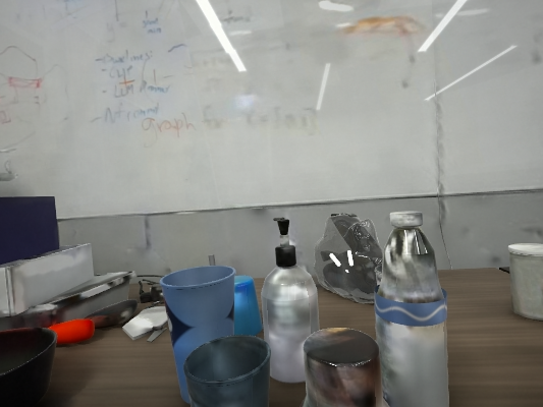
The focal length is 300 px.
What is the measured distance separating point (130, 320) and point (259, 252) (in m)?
0.35

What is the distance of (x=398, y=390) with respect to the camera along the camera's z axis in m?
0.26

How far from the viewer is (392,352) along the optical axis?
0.27 meters

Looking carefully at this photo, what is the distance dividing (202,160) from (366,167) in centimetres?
44.6

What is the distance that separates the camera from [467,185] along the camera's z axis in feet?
2.49

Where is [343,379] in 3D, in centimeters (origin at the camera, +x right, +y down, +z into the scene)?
(4.6, 11.1, 18.9)

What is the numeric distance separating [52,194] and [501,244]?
4.083 ft

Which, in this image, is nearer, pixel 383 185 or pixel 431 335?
pixel 431 335

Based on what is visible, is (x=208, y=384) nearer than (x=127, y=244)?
Yes

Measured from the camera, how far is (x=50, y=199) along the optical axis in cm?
62.3

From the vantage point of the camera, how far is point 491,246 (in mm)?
759

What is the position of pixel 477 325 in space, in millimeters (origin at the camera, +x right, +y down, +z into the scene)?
(321, 190, 457)

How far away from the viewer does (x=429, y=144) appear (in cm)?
76.8

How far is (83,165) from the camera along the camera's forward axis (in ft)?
2.93

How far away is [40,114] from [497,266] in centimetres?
132.6

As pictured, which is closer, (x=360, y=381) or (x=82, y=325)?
(x=360, y=381)

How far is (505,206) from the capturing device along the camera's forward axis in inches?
29.55
